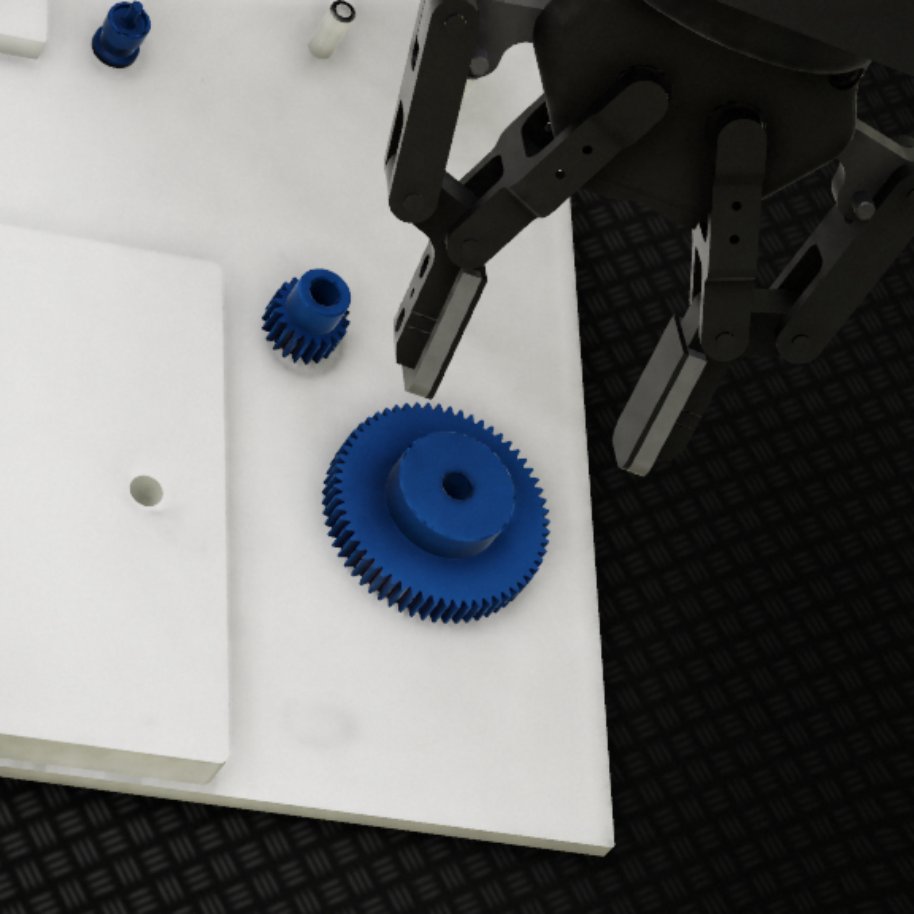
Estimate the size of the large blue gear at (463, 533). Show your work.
Real span ~ 6.2 cm
Edges: (341, 446), (529, 580)
Span in the image = sqrt((529 - 341)**2 + (580 - 446)**2) = 231 px
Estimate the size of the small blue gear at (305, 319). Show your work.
Real span ~ 2.7 cm
Edges: (282, 355), (336, 274)
Span in the image = sqrt((336 - 282)**2 + (355 - 274)**2) = 97 px
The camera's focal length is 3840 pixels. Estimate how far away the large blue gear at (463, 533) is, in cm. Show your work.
Distance from the camera = focal length * real span / span in the image = 3840 * 6.2 / 231 = 103.1 cm
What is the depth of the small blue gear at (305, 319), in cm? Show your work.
Distance from the camera = focal length * real span / span in the image = 3840 * 2.7 / 97 = 106.9 cm
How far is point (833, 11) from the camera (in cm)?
85.0
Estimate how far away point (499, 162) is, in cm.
95.8
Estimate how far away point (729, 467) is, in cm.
109.6
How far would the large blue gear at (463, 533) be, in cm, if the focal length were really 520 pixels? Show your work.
Distance from the camera = focal length * real span / span in the image = 520 * 6.2 / 231 = 14.0 cm
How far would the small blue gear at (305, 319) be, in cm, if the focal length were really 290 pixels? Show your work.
Distance from the camera = focal length * real span / span in the image = 290 * 2.7 / 97 = 8.1 cm
